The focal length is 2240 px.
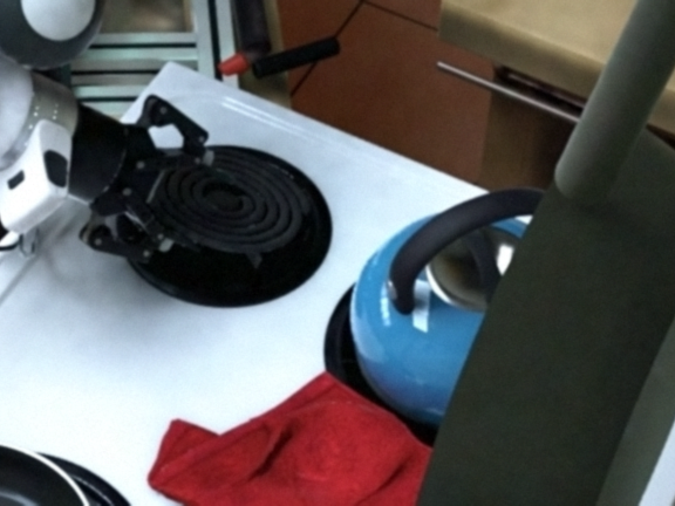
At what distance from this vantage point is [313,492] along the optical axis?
1.809 meters

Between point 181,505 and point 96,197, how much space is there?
26.7 centimetres

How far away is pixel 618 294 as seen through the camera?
32.04 inches

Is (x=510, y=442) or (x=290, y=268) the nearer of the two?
(x=510, y=442)

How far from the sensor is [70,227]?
6.542 ft

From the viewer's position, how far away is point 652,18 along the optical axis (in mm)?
743

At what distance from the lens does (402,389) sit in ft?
5.993

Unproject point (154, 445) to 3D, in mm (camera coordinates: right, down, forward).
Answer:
(-151, 159, 1844)

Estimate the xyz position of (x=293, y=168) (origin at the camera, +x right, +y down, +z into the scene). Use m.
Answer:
(-0.040, -0.078, 2.056)

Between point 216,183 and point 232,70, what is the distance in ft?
1.109

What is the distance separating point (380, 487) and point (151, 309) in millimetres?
276

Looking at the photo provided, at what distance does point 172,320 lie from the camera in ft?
6.341

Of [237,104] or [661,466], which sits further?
[237,104]

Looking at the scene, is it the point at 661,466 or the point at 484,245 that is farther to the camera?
the point at 484,245

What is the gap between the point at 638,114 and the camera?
2.555ft

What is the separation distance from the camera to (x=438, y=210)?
6.692 ft

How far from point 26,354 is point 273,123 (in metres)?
0.353

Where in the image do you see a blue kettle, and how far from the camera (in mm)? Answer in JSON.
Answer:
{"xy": [435, 335], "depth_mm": 1803}
